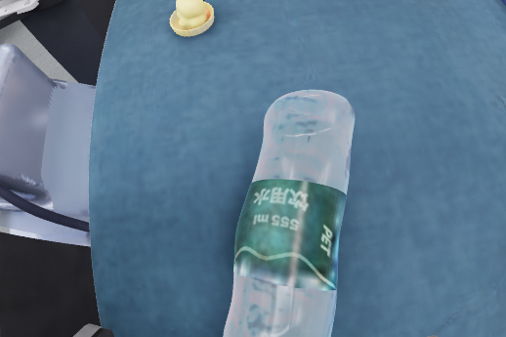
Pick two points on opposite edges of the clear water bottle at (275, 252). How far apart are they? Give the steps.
Real size: about 5.9 cm
Edge pixels: (234, 248), (337, 260)
Size in the image = sqrt((337 - 234)^2 + (260 - 248)^2) = 104 px
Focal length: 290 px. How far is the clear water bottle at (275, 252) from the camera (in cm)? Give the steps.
Depth = focal length * real size / size in the image = 290 * 5.9 / 104 = 16.5 cm
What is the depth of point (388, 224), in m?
0.207
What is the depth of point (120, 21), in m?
0.281
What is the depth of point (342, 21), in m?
0.273
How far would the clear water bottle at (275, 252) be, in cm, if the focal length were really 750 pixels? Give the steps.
Depth = focal length * real size / size in the image = 750 * 5.9 / 104 = 42.5 cm
